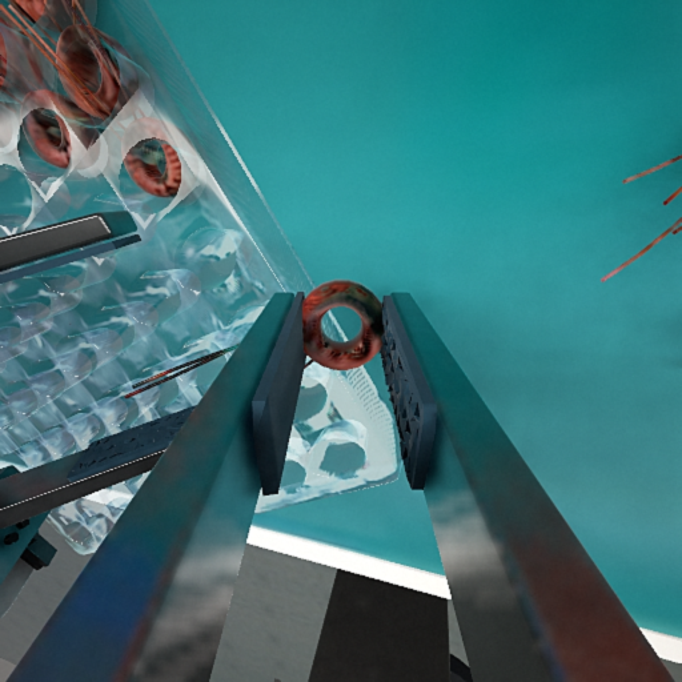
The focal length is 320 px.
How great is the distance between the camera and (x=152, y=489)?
0.110 feet

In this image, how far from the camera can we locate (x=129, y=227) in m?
0.093

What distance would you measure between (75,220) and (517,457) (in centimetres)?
10.5

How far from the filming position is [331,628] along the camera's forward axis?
35.4 cm

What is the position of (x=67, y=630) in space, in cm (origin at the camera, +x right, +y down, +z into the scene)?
(-2.0, 2.1, 2.3)

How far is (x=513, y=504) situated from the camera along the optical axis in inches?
1.25

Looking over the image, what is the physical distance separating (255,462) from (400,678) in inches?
16.36

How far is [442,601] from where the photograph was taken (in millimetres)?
377

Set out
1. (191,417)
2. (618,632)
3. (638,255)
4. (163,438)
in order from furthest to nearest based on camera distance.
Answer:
1. (163,438)
2. (638,255)
3. (191,417)
4. (618,632)

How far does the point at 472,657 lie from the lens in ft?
0.111

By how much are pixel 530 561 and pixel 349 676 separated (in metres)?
0.428

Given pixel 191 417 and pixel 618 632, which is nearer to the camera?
pixel 618 632

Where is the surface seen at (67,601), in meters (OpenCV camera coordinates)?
(-0.021, 0.020, 0.025)

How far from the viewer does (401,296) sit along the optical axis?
0.090 m

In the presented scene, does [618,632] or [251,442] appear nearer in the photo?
[618,632]

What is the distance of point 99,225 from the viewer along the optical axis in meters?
0.080
